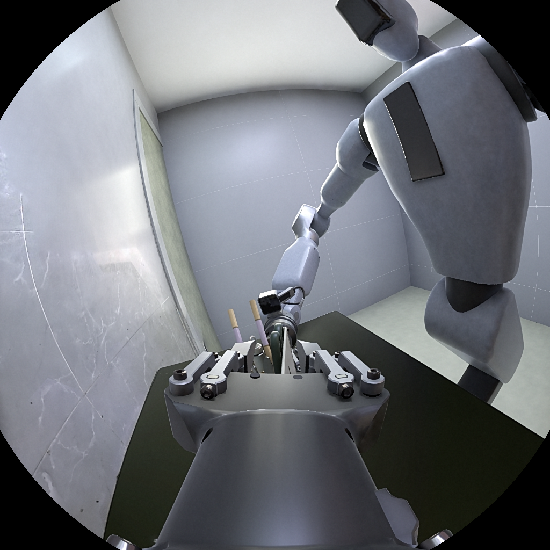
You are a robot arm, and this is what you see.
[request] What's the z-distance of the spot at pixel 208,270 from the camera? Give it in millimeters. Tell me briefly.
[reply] Its depth is about 1760 mm.
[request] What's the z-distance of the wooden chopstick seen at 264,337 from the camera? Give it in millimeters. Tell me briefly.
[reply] Its depth is about 286 mm.
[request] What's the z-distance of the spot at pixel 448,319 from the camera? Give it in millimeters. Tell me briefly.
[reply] Its depth is about 295 mm.
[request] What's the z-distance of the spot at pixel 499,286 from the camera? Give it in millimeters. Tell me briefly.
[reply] Its depth is about 220 mm.
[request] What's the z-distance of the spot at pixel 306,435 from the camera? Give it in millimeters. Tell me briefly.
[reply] Its depth is about 38 mm.
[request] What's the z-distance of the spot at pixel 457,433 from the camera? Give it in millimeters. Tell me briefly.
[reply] Its depth is about 160 mm.
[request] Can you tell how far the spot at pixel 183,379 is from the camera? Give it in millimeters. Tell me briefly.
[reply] Maybe 73 mm.
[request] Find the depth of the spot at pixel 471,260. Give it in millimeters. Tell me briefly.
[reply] Around 228 mm.
